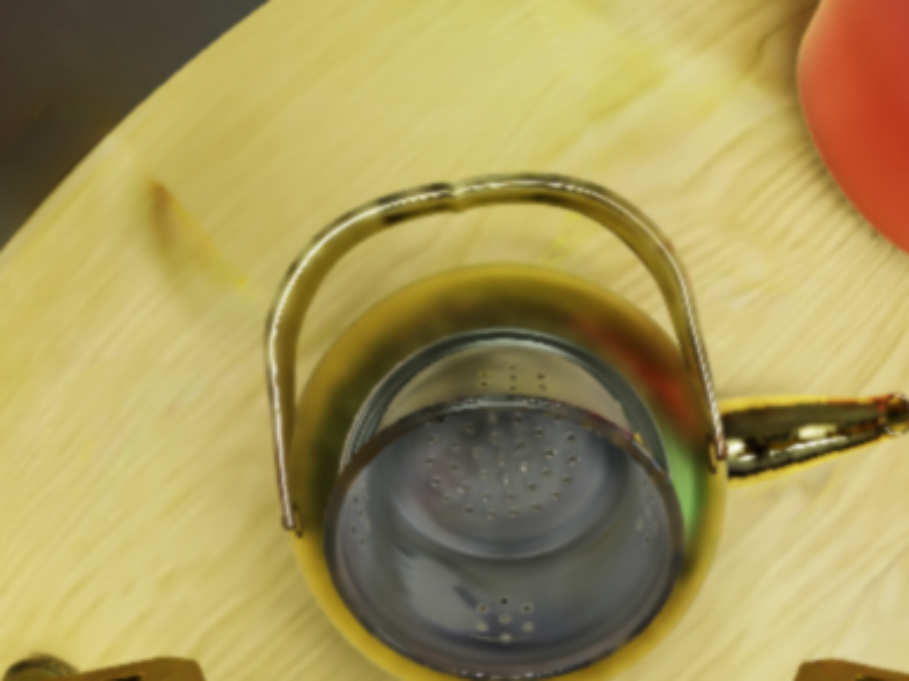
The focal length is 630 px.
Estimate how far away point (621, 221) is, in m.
0.156
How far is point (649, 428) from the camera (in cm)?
14.8
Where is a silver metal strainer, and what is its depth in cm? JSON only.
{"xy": [571, 541], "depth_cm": 17.1}
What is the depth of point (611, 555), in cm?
15.5
